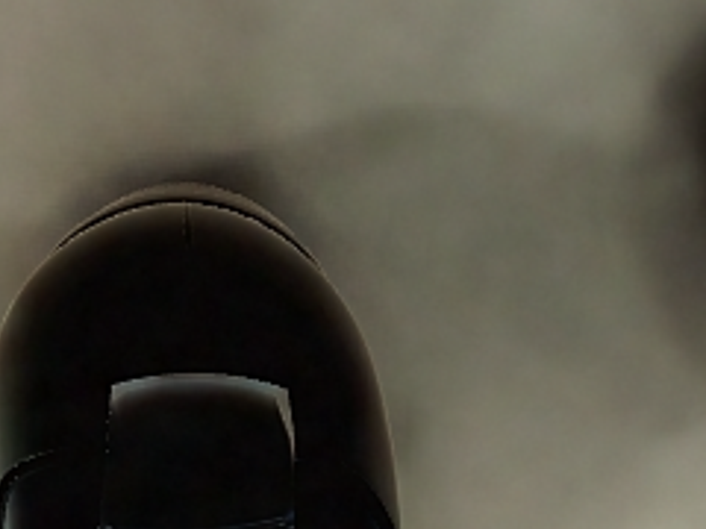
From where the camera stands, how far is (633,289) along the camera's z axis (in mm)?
220

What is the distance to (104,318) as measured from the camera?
0.12 m

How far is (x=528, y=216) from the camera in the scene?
0.21 metres

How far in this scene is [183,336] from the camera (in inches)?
4.78

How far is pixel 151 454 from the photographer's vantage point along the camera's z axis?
10.8cm

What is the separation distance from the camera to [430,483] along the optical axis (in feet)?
0.76

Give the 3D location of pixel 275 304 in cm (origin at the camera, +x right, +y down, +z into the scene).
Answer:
(-1.2, 0.6, 13.2)

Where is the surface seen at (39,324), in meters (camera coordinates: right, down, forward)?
(-0.046, 0.009, 0.131)

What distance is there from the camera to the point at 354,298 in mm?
210

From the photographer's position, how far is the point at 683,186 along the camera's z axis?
21.3 centimetres

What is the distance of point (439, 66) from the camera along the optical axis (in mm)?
194
